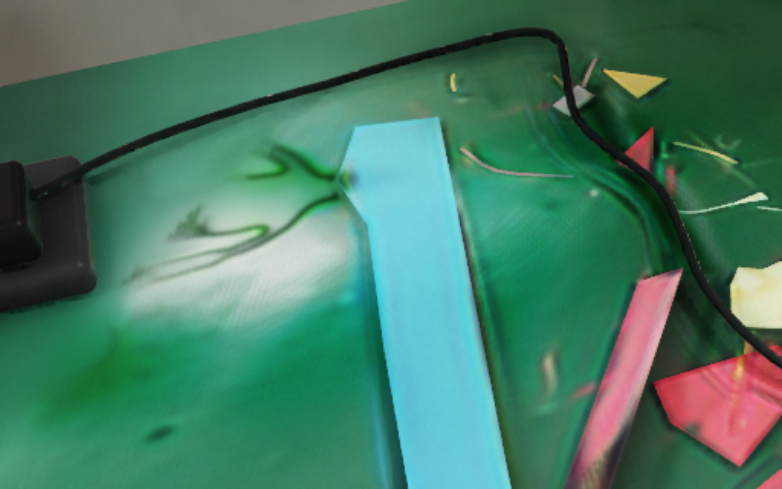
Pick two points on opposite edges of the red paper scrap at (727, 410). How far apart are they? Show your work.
True span ≈ 3.8 cm
Endpoints: (713, 363), (743, 463)
Apparent span = √((743 - 713)² + (463 - 363)²) = 104 px
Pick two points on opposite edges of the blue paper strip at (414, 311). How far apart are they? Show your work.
True span ≈ 3.6 cm
Endpoints: (380, 318), (474, 299)
Apparent span = √((474 - 380)² + (318 - 299)²) = 96 px
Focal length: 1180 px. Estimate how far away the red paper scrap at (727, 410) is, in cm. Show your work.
Depth = focal length · true span / apparent span = 1180 · 3.8 / 104 = 43.1 cm
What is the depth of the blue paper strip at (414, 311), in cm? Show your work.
Depth = focal length · true span / apparent span = 1180 · 3.6 / 96 = 44.2 cm
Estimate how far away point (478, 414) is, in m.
0.408
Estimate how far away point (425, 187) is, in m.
0.471
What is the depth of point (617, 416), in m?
0.401
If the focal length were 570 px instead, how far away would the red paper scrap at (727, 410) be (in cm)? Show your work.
Depth = focal length · true span / apparent span = 570 · 3.8 / 104 = 20.8 cm
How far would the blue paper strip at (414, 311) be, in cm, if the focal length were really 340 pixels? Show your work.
Depth = focal length · true span / apparent span = 340 · 3.6 / 96 = 12.8 cm
